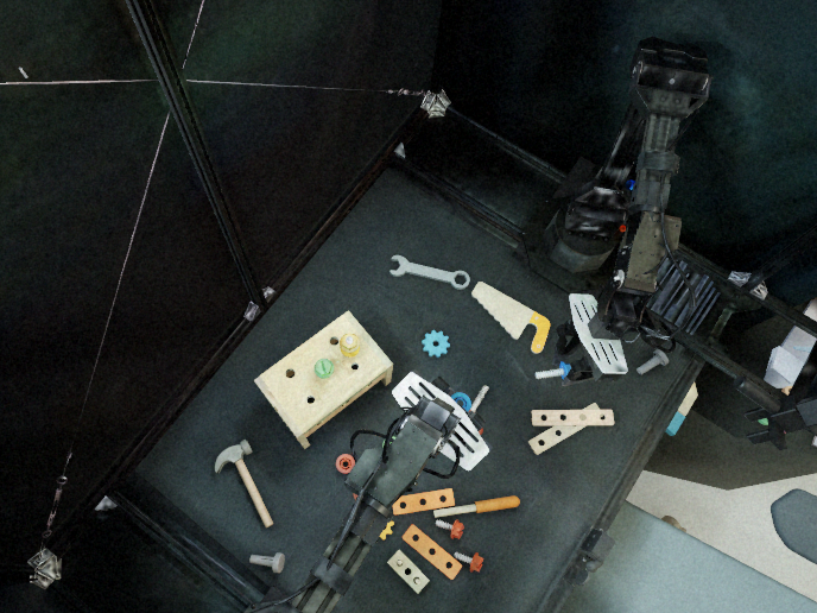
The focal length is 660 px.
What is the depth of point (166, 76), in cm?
66.1
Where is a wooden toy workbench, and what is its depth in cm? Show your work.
Pixel: (302, 422)
Edge pixels: (279, 414), (373, 340)
Size in pixels = √((373 − 279)² + (414 − 340)²) = 120 px
True size ≈ 20.5 cm
Depth = focal length × true size ÷ size in pixels = 660 × 20.5 ÷ 120 = 112.8 cm
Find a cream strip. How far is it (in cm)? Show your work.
Pixel: (572, 416)
Edge pixels: (532, 418), (613, 418)
Size in pixels = 613 − 532 = 81 px
True size ≈ 15.1 cm
Depth = focal length × true size ÷ size in pixels = 660 × 15.1 ÷ 81 = 123.0 cm
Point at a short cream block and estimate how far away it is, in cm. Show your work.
Pixel: (415, 570)
Edge pixels: (392, 556), (423, 587)
Size in pixels = √((423 − 392)² + (587 − 556)²) = 44 px
True size ≈ 7.2 cm
Depth = focal length × true size ÷ size in pixels = 660 × 7.2 ÷ 44 = 108.0 cm
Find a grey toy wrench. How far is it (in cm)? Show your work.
Pixel: (438, 276)
Edge pixels: (400, 266), (470, 280)
Size in pixels = √((470 − 400)² + (280 − 266)²) = 71 px
True size ≈ 14.2 cm
Depth = focal length × true size ÷ size in pixels = 660 × 14.2 ÷ 71 = 132.0 cm
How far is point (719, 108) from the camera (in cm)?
110.7
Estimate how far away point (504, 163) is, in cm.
141.9
